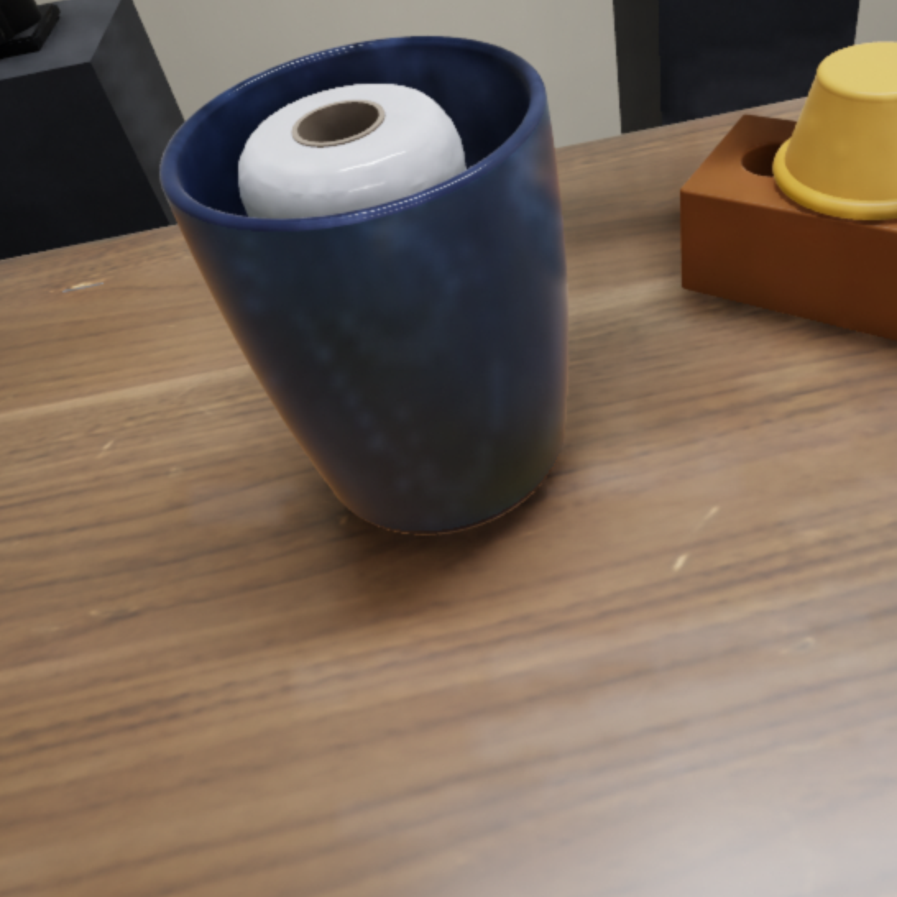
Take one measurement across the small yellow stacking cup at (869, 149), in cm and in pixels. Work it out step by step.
True size ≈ 5.2 cm
Edge pixels: (869, 42), (869, 219)
Apparent size = 219 − 42 = 177 px
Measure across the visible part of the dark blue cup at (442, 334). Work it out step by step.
True size ≈ 12.3 cm
Edge pixels: (314, 52), (519, 504)
Apparent size = √((519 − 314)² + (504 − 52)²) = 496 px
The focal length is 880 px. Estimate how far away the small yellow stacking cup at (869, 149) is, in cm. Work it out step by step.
Depth = focal length × true size / apparent size = 880 × 5.2 / 177 = 25.9 cm
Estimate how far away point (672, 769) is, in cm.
18.5
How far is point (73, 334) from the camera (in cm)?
33.1
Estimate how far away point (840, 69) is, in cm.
24.3
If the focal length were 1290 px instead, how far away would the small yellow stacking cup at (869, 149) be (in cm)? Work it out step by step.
Depth = focal length × true size / apparent size = 1290 × 5.2 / 177 = 37.9 cm
